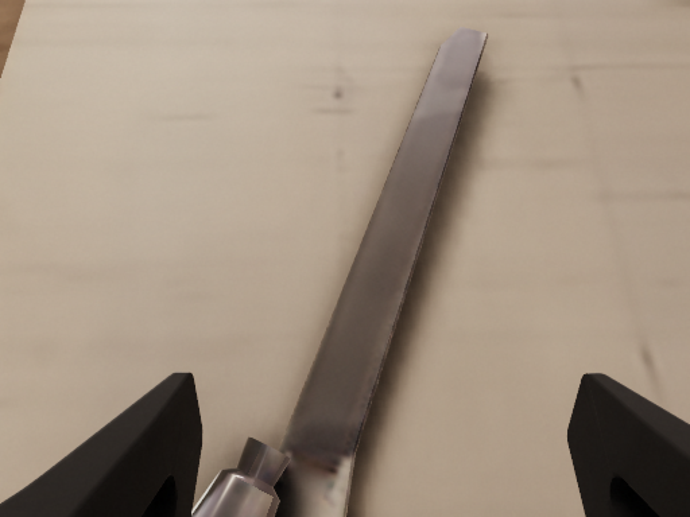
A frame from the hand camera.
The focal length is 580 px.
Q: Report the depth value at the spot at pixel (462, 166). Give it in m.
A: The depth is 0.218 m.
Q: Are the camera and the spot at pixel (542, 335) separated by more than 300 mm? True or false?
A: false
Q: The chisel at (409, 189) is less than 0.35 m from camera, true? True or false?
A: true
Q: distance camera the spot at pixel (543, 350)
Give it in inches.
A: The depth is 7.3 in.
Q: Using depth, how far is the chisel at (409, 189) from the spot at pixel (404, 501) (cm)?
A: Estimated: 10.1 cm.
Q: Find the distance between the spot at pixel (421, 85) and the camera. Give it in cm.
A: It's 23.5 cm away.
